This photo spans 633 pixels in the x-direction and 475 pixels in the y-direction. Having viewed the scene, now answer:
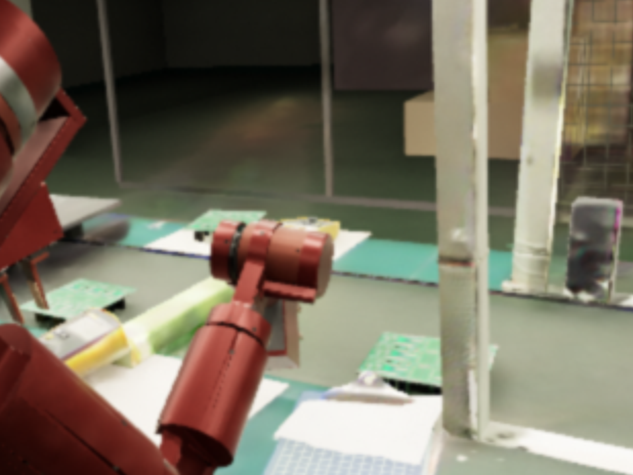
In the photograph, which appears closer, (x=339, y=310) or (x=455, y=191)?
(x=455, y=191)

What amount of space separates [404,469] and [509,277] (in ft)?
2.01

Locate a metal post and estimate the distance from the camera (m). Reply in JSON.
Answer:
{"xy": [466, 123], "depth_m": 0.819}

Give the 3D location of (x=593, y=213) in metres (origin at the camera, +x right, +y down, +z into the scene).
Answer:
(0.391, -0.034, 1.246)

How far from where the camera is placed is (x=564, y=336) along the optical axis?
1.19 m

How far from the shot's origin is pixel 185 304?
121.3 centimetres

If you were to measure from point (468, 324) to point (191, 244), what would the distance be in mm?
849

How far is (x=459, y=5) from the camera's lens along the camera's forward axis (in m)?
0.79

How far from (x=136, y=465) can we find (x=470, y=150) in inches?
19.62

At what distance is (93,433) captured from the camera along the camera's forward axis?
421 millimetres

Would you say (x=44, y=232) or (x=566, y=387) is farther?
(x=566, y=387)

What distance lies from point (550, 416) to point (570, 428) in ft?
0.10

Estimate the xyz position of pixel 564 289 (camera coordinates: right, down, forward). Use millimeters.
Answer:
(376, 80, 1336)

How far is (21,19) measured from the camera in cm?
38.4

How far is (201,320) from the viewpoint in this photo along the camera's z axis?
1.23 meters

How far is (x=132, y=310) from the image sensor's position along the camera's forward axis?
51.98 inches

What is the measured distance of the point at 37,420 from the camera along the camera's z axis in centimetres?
39.1

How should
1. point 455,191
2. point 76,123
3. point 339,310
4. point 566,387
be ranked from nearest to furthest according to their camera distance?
point 76,123 < point 455,191 < point 566,387 < point 339,310
